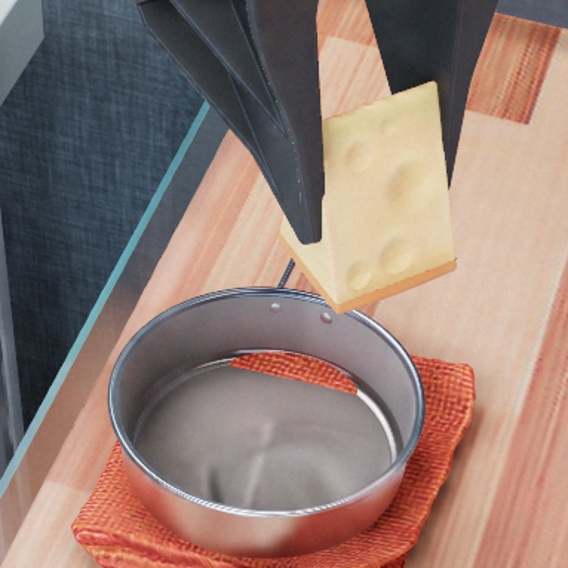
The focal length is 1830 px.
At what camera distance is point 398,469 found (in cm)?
55.6

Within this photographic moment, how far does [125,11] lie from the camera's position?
93.2cm

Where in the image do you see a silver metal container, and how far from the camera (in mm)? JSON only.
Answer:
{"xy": [227, 445], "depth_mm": 597}

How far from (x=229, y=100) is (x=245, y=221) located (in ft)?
0.66

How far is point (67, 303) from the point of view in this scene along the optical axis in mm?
1106

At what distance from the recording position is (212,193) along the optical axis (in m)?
0.69

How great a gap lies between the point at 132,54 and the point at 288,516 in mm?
458

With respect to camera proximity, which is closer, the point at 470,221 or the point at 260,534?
the point at 260,534

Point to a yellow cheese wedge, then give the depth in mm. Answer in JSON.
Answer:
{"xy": [365, 199], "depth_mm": 479}

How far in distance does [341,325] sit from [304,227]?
0.13 metres

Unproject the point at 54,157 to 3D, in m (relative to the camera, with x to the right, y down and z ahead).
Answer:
(-0.127, -0.070, 1.023)

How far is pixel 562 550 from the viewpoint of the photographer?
0.58m

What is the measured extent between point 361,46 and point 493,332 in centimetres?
16.6

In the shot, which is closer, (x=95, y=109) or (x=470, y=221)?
(x=470, y=221)

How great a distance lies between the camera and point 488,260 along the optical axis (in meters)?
0.67

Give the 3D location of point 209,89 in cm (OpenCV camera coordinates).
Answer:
(-1.9, -5.1, 48.2)

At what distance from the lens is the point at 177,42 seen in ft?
1.57

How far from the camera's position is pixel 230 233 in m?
0.68
